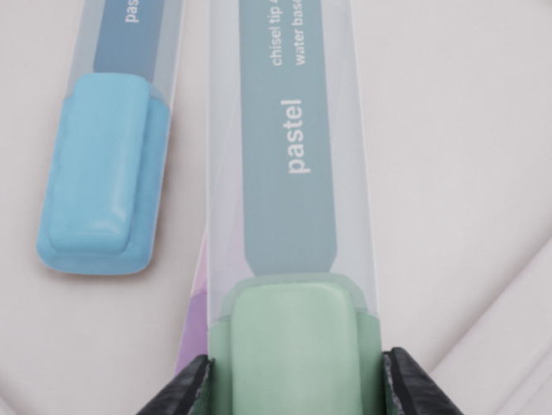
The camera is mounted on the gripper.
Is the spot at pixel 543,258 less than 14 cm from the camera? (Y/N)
N

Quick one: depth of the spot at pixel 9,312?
21.6 cm

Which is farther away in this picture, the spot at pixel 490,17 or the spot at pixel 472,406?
The spot at pixel 490,17

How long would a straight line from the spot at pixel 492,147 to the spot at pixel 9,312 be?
11.6 cm

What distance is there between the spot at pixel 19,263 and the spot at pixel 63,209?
2.4 cm

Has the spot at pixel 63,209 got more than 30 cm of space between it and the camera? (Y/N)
N

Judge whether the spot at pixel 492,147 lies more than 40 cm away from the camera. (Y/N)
N

